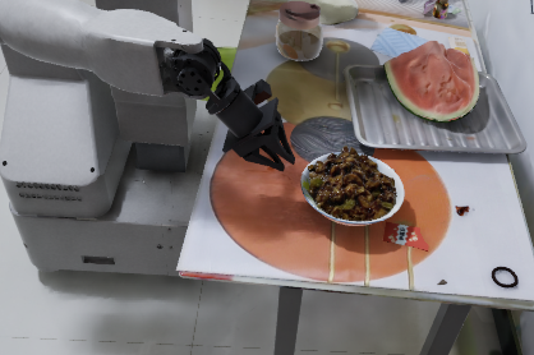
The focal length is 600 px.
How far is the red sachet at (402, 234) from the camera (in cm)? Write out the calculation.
Actual size: about 7.0 cm
Opposite edges: (384, 230), (423, 239)
Size in the image = sqrt((423 - 384)^2 + (239 - 230)^2) = 40 px
Distance from the camera = focal length * actual size / size in the image = 600 * 7.0 / 40 = 105.0 cm
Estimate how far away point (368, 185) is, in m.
1.025
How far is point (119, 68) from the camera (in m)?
0.871
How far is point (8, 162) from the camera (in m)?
1.279
